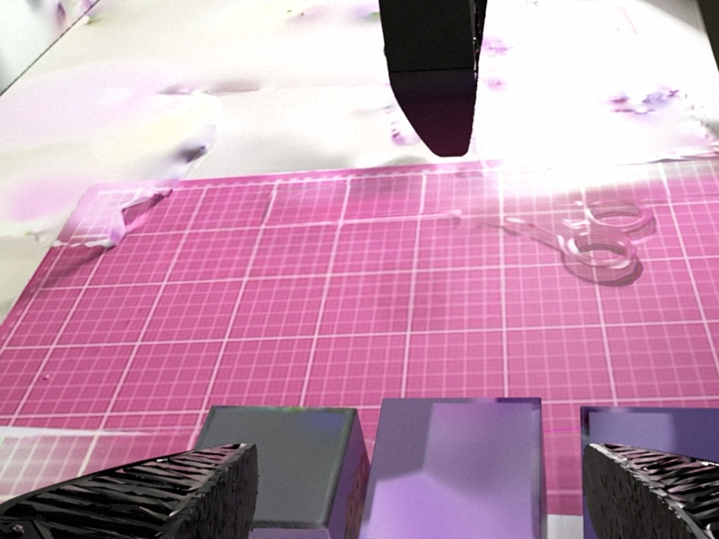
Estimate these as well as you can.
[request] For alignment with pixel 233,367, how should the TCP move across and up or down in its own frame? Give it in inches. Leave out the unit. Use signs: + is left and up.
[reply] (3.4, -2.7)
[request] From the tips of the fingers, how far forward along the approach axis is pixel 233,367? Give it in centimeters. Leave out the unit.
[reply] 29.3
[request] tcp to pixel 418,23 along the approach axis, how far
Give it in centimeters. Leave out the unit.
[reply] 9.9
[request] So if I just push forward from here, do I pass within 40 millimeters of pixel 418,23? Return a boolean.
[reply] false
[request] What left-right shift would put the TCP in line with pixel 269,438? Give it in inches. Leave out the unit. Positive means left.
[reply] 2.0
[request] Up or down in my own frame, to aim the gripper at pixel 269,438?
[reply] down
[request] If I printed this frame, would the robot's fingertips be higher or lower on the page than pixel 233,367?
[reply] lower
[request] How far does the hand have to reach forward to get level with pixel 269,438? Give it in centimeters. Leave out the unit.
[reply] 16.9
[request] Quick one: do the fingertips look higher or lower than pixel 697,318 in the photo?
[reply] lower
